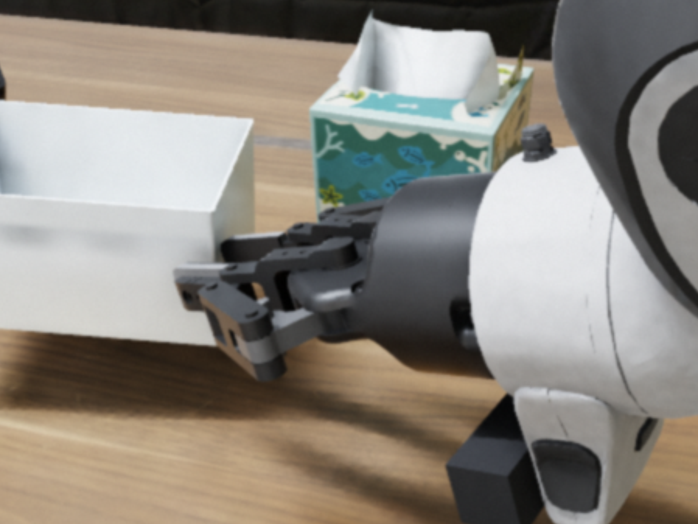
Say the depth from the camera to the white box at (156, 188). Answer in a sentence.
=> I'd say 51.9 cm.
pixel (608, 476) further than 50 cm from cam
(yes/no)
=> no
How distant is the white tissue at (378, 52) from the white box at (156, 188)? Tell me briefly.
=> Approximately 15.9 cm.
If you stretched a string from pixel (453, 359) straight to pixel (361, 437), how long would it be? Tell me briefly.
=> ~17.7 cm
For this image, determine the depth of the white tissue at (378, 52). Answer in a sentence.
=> The depth is 52.6 cm.
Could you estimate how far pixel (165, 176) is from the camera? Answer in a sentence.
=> The camera is 51.4 cm from pixel (165, 176).
